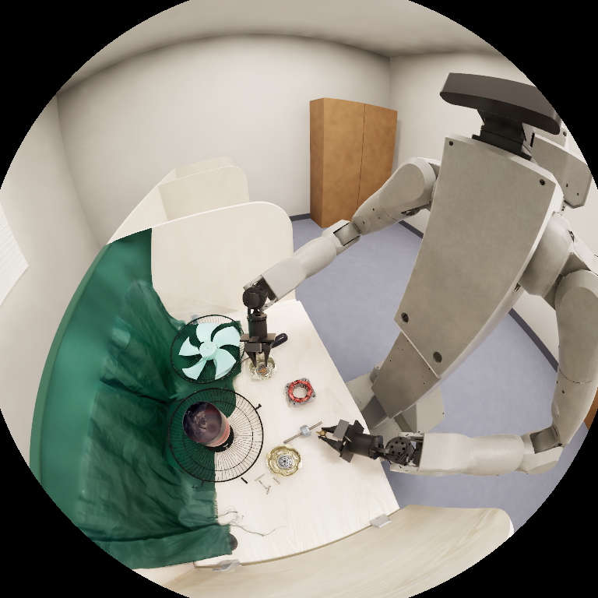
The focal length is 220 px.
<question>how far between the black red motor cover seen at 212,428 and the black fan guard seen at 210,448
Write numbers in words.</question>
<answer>eight centimetres</answer>
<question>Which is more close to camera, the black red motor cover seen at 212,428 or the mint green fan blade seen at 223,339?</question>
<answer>the black red motor cover</answer>
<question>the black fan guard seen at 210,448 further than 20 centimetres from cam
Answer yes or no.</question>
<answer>yes</answer>
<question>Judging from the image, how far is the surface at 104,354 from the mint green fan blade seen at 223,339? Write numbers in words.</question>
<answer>forty-six centimetres</answer>
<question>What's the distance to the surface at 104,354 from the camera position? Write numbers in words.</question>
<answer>thirty-three centimetres</answer>
